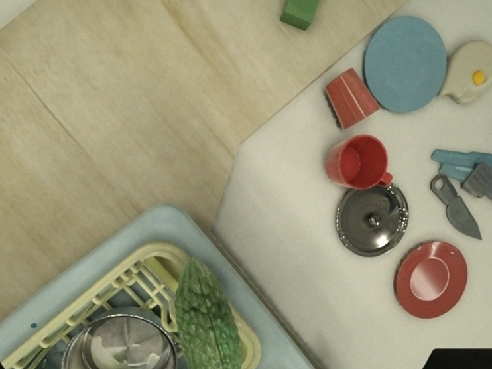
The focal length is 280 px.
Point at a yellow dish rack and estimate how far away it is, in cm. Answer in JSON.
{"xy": [159, 259], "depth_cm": 26.1}
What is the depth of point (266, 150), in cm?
32.4
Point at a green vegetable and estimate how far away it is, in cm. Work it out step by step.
Position in the image: (219, 352)
Opposite edges: (177, 331), (234, 318)
Size in the image = sqrt((234 - 177)^2 + (331 - 318)^2) = 58 px
True size ≈ 4.0 cm
Distance = focal length * true size / size in the image = 280 * 4.0 / 58 = 19.3 cm
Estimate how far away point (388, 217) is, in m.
0.355
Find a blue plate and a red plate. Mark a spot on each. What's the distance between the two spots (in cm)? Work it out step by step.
Blue plate: at (405, 57), depth ≈ 33.2 cm
Red plate: at (426, 296), depth ≈ 37.8 cm
Offset in the image plane ≈ 29.8 cm
Depth offset = 37.8 - 33.2 = 4.6 cm
Straight-line distance = sqrt(offset in the image plane^2 + depth offset^2) = sqrt(29.8^2 + 4.6^2) = 30.2 cm
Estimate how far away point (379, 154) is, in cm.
31.0
